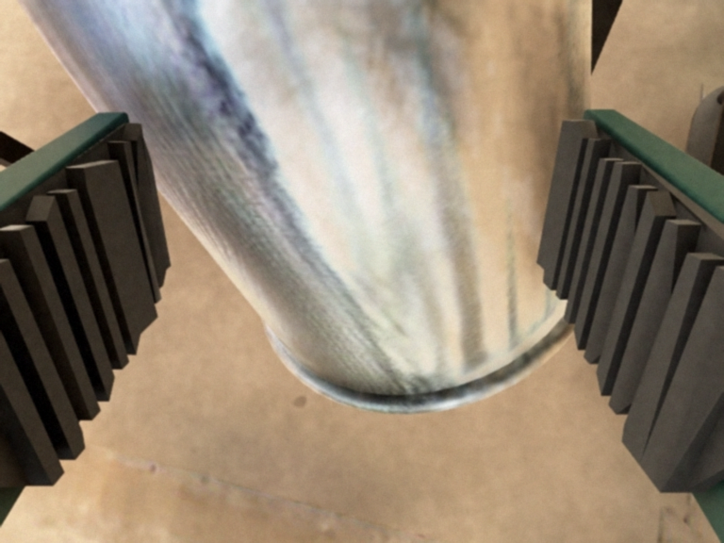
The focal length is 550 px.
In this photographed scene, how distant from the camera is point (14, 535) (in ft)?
3.475

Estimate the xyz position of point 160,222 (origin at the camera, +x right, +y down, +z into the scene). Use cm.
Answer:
(-3.0, -0.7, 8.3)

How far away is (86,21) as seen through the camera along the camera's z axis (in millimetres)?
70

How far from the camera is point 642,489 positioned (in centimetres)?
89.1

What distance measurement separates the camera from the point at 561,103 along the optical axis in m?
0.092

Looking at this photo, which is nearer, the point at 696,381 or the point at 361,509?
the point at 696,381

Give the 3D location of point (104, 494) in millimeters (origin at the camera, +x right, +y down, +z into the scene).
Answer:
(-492, 426, 1046)

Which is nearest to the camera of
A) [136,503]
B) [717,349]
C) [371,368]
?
[717,349]

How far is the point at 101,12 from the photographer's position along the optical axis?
0.068m

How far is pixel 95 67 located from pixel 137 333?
0.038 metres

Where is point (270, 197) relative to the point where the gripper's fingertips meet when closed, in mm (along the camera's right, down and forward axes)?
(-14, 0, 4)

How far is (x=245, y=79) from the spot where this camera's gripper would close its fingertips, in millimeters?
22

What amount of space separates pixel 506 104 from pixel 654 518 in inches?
39.68

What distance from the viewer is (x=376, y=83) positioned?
0.234 ft

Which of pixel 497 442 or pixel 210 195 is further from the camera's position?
pixel 497 442

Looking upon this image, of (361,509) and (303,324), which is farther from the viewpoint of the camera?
(361,509)

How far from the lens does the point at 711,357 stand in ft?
0.140

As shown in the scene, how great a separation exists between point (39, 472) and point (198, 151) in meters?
0.048

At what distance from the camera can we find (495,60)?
3.00 inches

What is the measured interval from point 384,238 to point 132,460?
111.8 centimetres

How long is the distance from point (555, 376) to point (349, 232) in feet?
3.089

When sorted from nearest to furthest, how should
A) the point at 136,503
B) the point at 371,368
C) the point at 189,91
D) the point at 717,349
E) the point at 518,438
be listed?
1. the point at 717,349
2. the point at 189,91
3. the point at 371,368
4. the point at 518,438
5. the point at 136,503

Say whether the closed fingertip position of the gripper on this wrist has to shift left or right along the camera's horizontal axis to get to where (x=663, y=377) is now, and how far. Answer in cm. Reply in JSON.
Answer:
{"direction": "right", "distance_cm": 2.8}

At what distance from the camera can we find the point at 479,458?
3.093ft

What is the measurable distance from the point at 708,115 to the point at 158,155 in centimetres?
85.3

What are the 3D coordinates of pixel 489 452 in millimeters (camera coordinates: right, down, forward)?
(220, 310, 942)

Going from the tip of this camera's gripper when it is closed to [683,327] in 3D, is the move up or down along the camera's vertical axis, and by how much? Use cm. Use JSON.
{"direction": "down", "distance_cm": 1.6}
